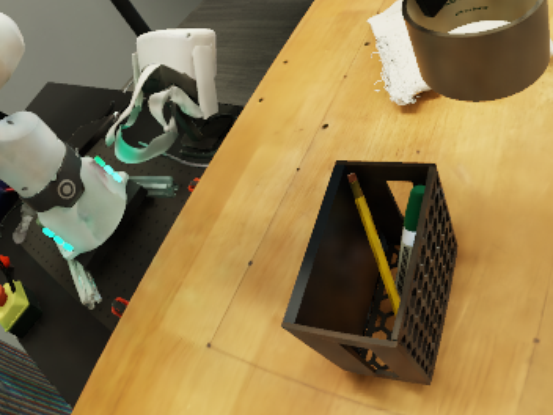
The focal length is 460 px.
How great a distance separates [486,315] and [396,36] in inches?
15.78

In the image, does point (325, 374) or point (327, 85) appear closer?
point (325, 374)

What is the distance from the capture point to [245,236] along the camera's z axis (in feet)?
1.739

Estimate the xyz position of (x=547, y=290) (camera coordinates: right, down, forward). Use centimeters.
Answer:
(23.0, 7.8, 34.4)

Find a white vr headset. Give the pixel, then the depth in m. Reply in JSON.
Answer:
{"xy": [170, 47], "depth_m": 0.688}

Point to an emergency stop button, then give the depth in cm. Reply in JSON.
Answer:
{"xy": [18, 323], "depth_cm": 75.1}

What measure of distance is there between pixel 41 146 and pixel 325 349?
0.517 meters

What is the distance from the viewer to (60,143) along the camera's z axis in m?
0.661

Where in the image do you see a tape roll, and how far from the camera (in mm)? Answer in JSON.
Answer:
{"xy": [520, 49], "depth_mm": 206}

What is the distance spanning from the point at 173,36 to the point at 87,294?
0.443 meters

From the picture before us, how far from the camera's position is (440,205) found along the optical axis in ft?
1.073

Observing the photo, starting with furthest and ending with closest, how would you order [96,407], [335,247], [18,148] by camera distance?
[18,148] → [96,407] → [335,247]

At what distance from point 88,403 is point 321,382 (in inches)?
11.64

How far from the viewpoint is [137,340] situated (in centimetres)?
51.7

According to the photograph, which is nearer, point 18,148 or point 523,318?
point 523,318

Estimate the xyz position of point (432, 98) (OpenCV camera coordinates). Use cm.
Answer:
(18.7, -12.9, 51.5)

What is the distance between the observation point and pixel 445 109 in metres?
0.498

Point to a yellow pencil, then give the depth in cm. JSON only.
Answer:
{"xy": [365, 219], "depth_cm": 34.2}

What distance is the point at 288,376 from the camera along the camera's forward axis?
41.5 centimetres

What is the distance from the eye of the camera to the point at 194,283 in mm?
526

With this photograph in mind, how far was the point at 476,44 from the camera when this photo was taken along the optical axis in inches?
8.11
